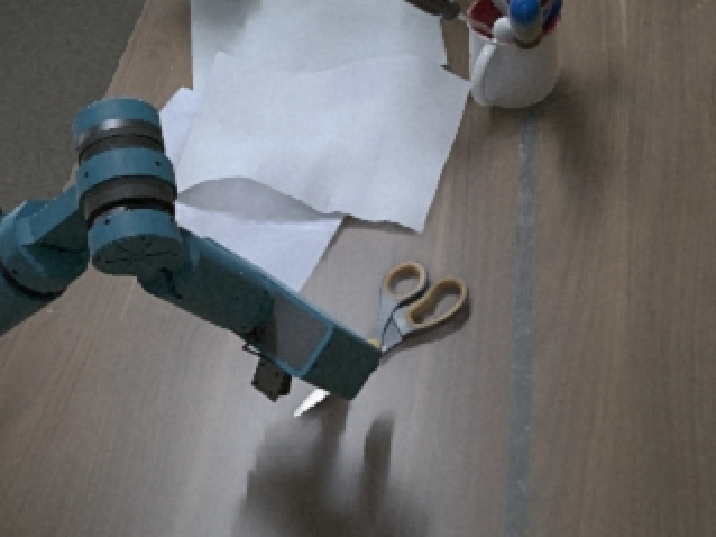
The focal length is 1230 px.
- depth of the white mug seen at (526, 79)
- 1.25 m
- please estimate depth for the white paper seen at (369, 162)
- 1.24 m
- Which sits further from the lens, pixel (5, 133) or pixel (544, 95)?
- pixel (5, 133)
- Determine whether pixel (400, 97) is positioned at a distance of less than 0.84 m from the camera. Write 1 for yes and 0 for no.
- 0
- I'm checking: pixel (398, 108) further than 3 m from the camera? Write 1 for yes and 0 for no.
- 0
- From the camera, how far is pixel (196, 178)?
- 1.22 m
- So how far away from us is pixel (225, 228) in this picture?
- 1.20 m
